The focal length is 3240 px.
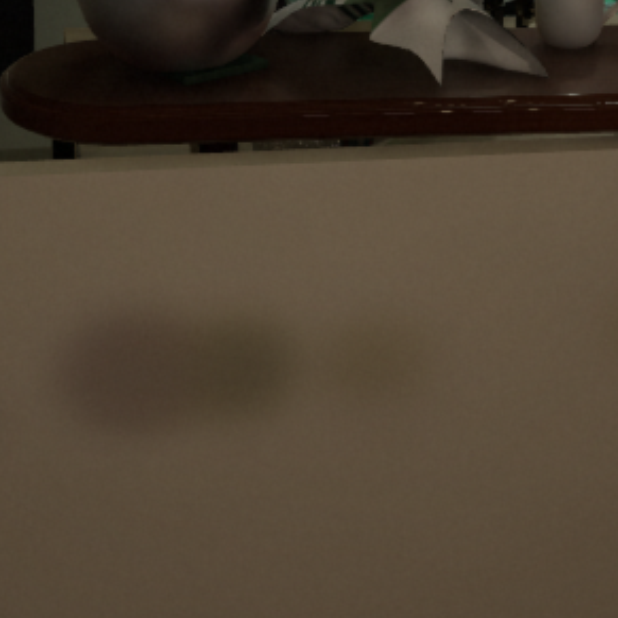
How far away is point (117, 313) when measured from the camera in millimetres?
3568

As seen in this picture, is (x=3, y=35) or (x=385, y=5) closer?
(x=385, y=5)

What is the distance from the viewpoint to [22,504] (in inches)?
143.30

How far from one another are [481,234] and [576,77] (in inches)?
8.48

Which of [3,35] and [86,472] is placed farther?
[3,35]

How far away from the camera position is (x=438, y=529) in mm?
3731

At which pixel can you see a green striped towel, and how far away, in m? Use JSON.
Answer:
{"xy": [464, 24], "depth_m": 3.666}

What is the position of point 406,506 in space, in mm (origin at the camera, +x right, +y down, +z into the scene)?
(112, 226, 3713)

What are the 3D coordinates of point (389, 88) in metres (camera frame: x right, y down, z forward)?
(0.090, -0.246, 3.606)

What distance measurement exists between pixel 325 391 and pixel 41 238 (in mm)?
372

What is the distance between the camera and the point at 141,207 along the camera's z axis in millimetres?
3525

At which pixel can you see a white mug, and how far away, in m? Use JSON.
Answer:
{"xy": [574, 13], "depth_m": 3.706}

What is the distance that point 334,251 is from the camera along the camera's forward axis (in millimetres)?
3579

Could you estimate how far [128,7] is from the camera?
3558 millimetres

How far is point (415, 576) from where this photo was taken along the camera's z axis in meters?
3.750

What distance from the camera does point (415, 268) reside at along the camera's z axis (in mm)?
3601

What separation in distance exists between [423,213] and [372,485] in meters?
0.333

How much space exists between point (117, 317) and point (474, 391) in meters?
0.418
